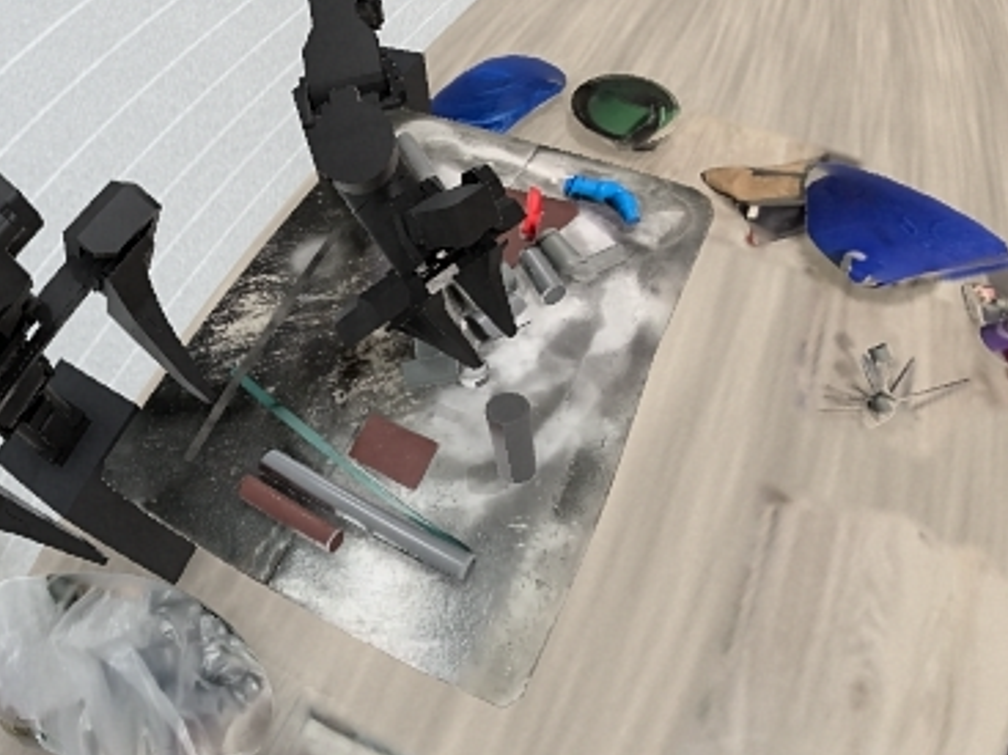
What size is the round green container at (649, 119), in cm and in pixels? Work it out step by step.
Physical size ~ 18.9 cm
Edge pixels: (574, 112), (681, 112)
Size in pixels = 681 - 574 = 107 px
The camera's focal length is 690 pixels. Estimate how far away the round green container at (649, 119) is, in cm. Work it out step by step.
Distance = focal length * physical size / size in pixels = 690 * 18.9 / 107 = 121.9 cm
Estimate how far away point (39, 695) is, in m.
0.55
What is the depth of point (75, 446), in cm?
57.1
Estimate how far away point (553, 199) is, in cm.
75.0
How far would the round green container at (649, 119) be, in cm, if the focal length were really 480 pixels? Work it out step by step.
Distance = focal length * physical size / size in pixels = 480 * 18.9 / 107 = 84.8 cm
